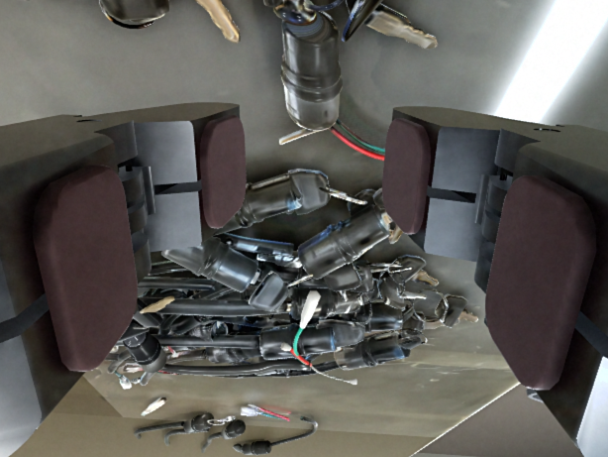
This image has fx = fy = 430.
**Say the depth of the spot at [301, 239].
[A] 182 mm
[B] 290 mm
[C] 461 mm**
B

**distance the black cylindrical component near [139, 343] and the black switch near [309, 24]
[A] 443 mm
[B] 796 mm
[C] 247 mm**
C

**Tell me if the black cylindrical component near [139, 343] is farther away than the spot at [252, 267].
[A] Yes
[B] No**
A

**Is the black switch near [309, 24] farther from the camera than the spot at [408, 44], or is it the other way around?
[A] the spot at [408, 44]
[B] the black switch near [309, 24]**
A

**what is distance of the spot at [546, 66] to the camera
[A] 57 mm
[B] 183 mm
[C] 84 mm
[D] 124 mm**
B

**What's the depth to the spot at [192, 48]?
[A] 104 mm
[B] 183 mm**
B

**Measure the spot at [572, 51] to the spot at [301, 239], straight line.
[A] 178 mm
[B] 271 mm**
A

